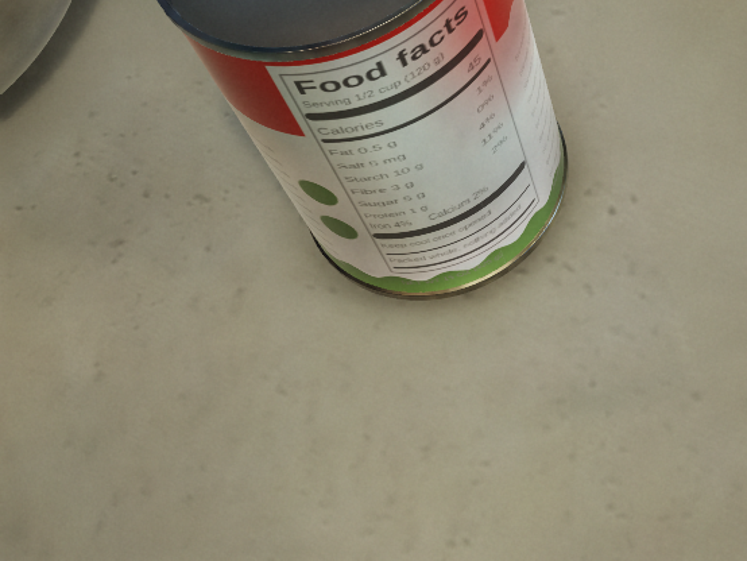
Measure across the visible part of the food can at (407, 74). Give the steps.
Actual span ~ 7.1 cm
Edge pixels: (240, 122), (535, 39)
Span in the image = sqrt((535 - 240)**2 + (122 - 39)**2) = 306 px
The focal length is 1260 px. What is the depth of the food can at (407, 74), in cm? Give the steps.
Distance from the camera = focal length * actual span / span in the image = 1260 * 7.1 / 306 = 29.2 cm
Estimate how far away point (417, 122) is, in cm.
27.3
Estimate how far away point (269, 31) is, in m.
0.255
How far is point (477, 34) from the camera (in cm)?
26.6
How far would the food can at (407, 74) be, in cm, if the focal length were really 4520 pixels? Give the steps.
Distance from the camera = focal length * actual span / span in the image = 4520 * 7.1 / 306 = 104.9 cm
